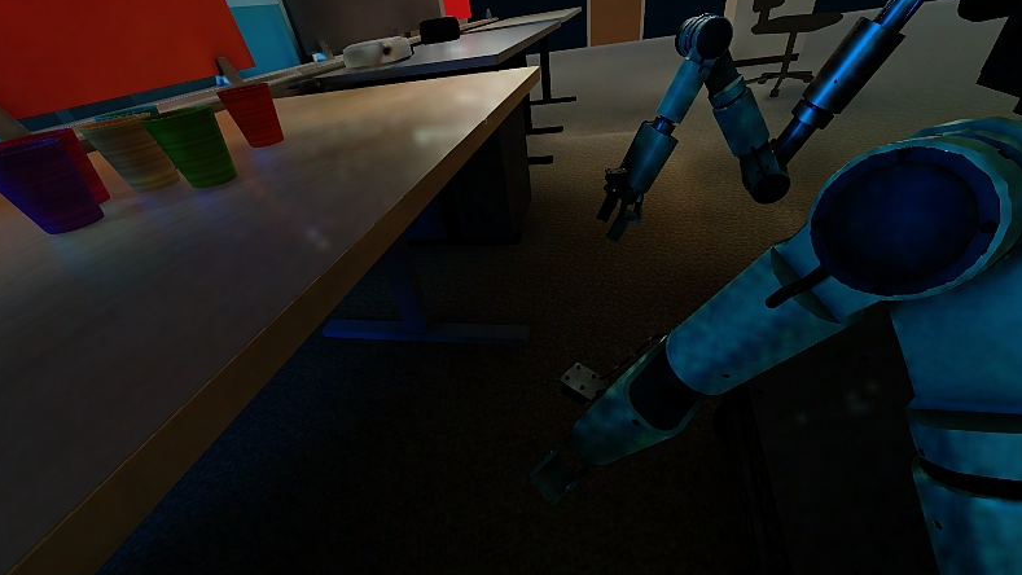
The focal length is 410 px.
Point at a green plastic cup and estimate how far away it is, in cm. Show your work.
Pixel: (178, 130)
Endpoints: (174, 110), (204, 188)
Apparent size = sqrt((204 - 174)^2 + (188 - 110)^2) = 84 px
Actual size ≈ 10.6 cm
Distance = focal length * actual size / apparent size = 410 * 10.6 / 84 = 51.7 cm
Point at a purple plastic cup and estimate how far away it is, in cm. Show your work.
Pixel: (35, 167)
Endpoints: (16, 207), (66, 150)
Apparent size = sqrt((66 - 16)^2 + (207 - 150)^2) = 76 px
Actual size ≈ 7.7 cm
Distance = focal length * actual size / apparent size = 410 * 7.7 / 76 = 41.5 cm
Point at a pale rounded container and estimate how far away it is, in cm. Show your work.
Pixel: (377, 55)
Endpoints: (343, 59), (410, 48)
Apparent size = sqrt((410 - 343)^2 + (59 - 48)^2) = 68 px
Actual size ≈ 25.9 cm
Distance = focal length * actual size / apparent size = 410 * 25.9 / 68 = 156.2 cm
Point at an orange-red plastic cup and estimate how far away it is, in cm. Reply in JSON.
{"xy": [258, 123], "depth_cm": 65.9}
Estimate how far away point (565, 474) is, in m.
0.35
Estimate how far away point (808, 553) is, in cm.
44.1
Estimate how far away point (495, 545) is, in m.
0.86
